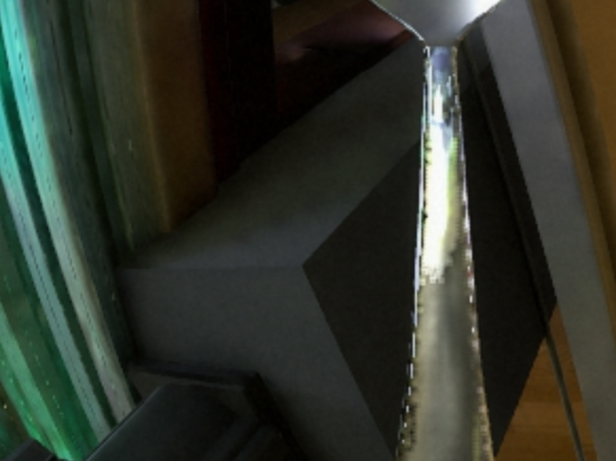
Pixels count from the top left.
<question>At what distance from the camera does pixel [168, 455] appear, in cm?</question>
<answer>20.8 cm</answer>
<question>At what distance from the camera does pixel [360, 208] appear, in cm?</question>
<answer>20.9 cm</answer>
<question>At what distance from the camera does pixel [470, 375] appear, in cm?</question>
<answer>11.1 cm</answer>
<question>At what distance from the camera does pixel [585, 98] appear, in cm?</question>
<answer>19.0 cm</answer>
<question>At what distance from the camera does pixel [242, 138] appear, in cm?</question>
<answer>30.1 cm</answer>
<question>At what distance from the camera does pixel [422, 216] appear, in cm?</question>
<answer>11.3 cm</answer>
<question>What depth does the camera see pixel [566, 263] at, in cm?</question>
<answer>20.5 cm</answer>
